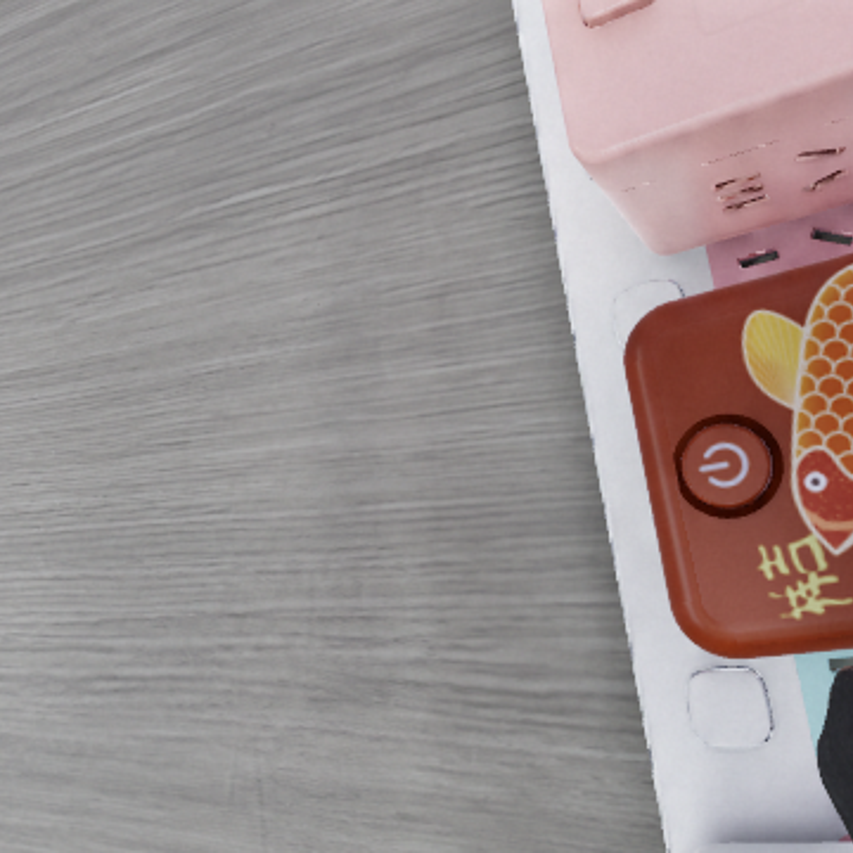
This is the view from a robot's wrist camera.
The distance from the fingertips to the spot at pixel 828,612 is 85 mm.
The distance from the fingertips to the spot at pixel 306,747 is 207 mm.
